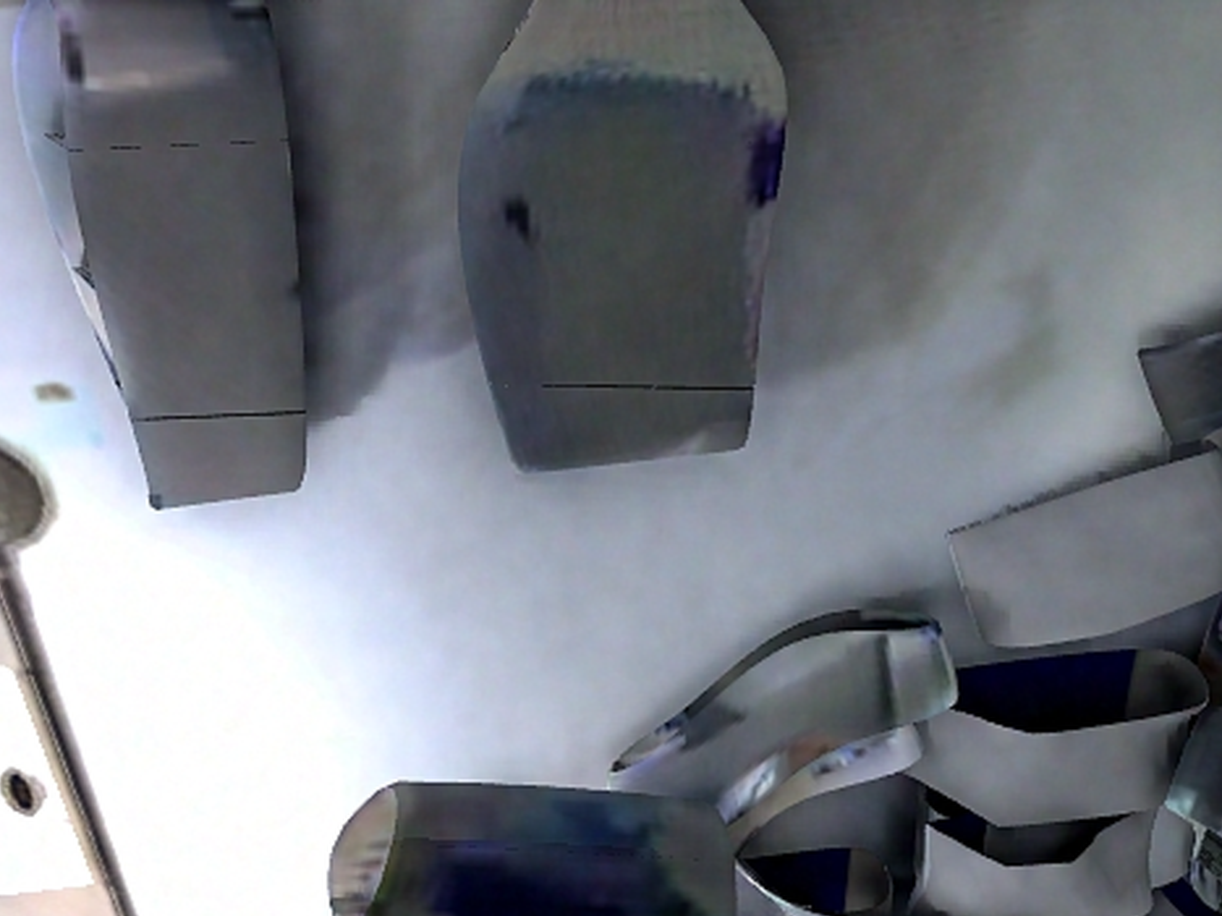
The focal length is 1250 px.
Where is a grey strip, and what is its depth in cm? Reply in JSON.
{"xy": [1089, 553], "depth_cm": 26.1}
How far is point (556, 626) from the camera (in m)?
0.278
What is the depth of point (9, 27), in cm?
20.7
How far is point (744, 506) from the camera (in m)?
0.263
